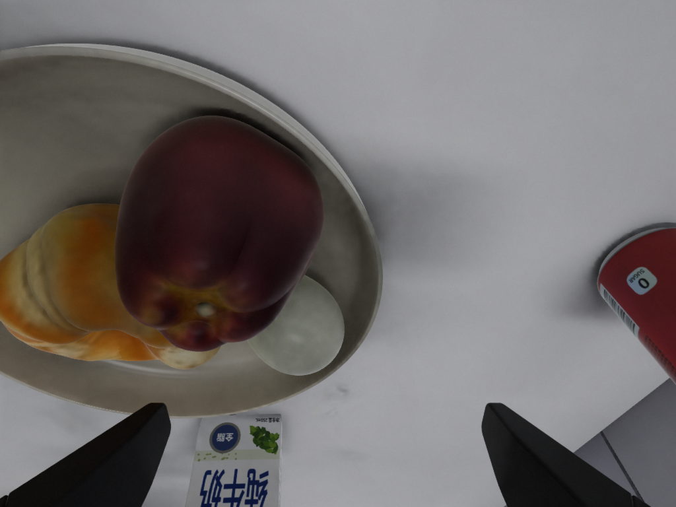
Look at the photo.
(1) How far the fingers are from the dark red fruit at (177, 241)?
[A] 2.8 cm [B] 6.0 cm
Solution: B
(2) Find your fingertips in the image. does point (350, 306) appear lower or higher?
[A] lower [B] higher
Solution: B
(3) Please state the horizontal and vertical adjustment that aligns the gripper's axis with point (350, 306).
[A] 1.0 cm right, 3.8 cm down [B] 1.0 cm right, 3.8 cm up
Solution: A
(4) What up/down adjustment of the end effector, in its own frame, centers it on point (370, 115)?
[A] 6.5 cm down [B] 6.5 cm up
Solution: B
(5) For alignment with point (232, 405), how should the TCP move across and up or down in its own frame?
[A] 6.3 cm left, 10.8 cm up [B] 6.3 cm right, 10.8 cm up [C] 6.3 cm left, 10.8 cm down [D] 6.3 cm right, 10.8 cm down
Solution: C
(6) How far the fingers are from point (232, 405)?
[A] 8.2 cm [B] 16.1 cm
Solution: B
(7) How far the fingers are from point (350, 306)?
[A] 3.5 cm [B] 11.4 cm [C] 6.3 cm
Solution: B
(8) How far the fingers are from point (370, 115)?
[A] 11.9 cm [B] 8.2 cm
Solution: A
